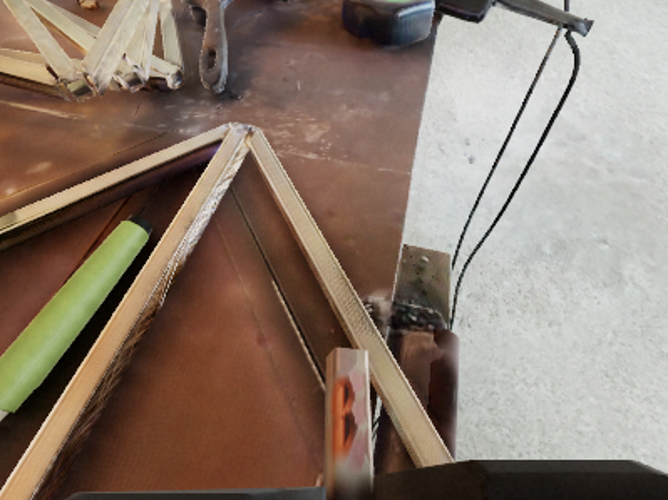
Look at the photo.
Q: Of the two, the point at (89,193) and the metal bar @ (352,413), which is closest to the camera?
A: The metal bar @ (352,413)
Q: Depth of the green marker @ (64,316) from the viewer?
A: About 15 centimeters
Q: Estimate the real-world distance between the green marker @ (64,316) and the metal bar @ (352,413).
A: About 14 centimeters
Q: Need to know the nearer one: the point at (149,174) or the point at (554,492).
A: The point at (554,492)
